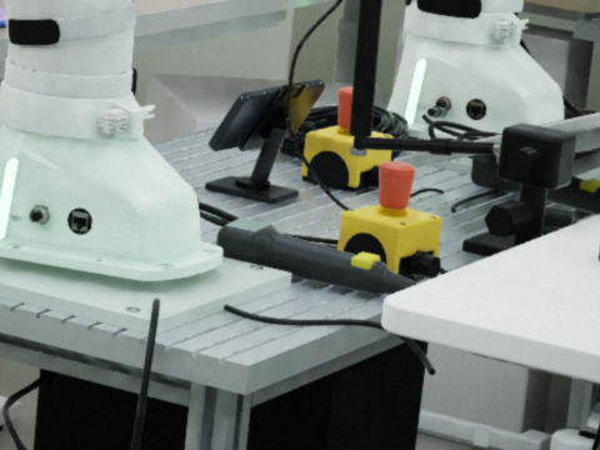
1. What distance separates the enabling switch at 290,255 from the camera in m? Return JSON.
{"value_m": 2.77}
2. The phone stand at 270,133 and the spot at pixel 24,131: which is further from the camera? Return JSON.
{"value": "phone stand at 270,133"}
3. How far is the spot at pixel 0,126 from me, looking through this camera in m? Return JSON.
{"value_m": 2.72}
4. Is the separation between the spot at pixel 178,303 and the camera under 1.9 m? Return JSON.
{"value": false}
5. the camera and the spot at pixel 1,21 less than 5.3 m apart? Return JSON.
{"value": true}
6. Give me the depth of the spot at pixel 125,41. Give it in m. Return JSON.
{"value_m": 2.68}
